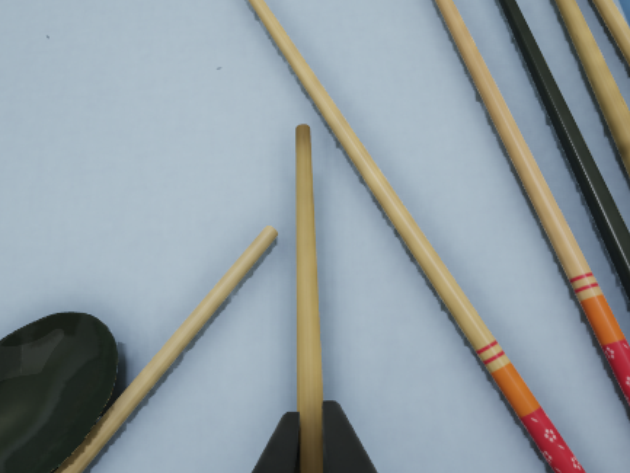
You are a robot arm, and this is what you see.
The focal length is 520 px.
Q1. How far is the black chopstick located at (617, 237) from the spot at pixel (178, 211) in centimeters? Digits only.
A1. 11.9

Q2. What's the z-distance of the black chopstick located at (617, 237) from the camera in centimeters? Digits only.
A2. 14.1

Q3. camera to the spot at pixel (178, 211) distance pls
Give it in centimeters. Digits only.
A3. 15.1

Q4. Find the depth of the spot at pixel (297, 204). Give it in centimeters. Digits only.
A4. 12.9

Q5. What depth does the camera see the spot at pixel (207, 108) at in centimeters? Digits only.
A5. 16.3

